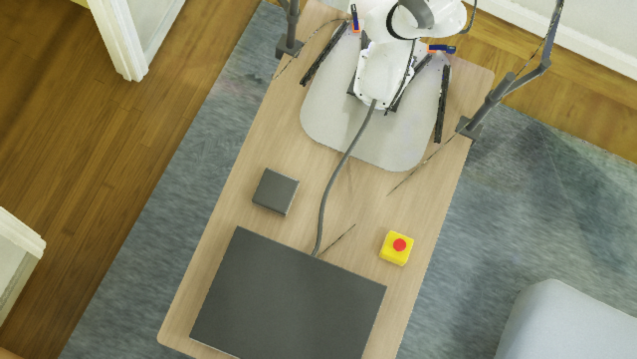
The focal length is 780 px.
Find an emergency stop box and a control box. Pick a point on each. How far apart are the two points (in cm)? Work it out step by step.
Emergency stop box: pixel (403, 244), depth ≈ 231.4 cm
Control box: pixel (304, 309), depth ≈ 223.7 cm
Difference across the image ≈ 34.6 cm
Depth difference = 231.4 - 223.7 = 7.7 cm
Total distance = sqrt(difference across the image^2 + depth difference^2) = sqrt(34.6^2 + 7.7^2) = 35.4 cm
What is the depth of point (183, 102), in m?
3.273
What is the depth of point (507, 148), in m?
3.329
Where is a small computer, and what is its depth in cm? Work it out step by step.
Pixel: (284, 189)
Edges: (267, 211), (283, 173)
Span in pixels = sqrt((283 - 267)^2 + (211 - 173)^2) = 41 px
Physical span ≈ 12.5 cm
Distance = focal length * physical span / span in pixels = 780 * 12.5 / 41 = 237.8 cm
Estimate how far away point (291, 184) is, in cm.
237.2
